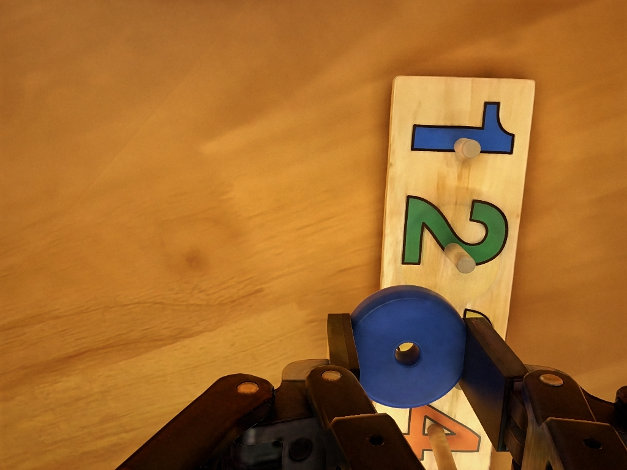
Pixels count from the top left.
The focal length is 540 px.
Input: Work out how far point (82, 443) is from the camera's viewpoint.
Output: I'd say 249 mm.
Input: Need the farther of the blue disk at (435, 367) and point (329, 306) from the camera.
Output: That would be point (329, 306).
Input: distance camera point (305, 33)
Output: Somewhere near 208 mm.
